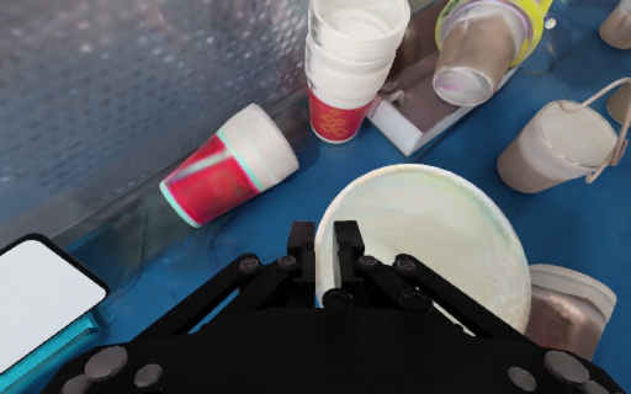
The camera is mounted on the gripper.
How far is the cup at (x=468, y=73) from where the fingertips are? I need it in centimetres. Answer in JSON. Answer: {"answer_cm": 24.5}
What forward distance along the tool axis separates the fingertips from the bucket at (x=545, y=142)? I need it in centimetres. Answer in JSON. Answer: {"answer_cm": 15.8}
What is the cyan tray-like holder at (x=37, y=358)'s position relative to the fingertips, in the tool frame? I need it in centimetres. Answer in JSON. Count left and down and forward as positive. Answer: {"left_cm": 21.4, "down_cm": 14.4, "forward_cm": 6.1}
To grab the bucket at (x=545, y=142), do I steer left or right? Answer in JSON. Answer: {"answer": "right"}
